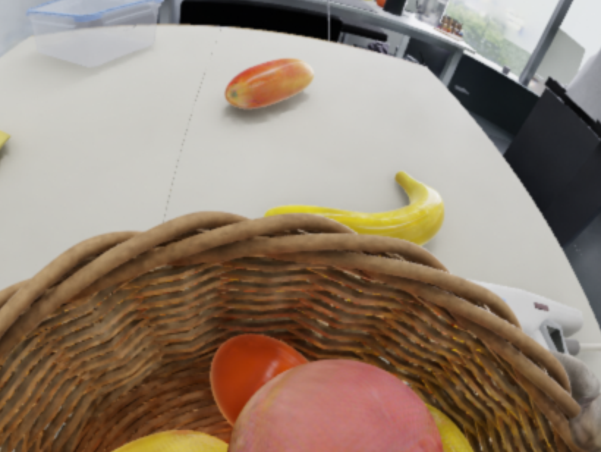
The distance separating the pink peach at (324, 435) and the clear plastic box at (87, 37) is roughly 45.9 cm.
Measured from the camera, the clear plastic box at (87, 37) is 31.9 cm away.
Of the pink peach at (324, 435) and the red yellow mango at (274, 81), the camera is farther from the red yellow mango.
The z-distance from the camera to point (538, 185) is 44.9 cm.
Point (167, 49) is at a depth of 42.1 cm.
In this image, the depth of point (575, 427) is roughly 6.6 cm.
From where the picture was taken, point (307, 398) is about 7.0 cm away.
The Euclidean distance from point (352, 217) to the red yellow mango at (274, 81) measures 17.9 cm.
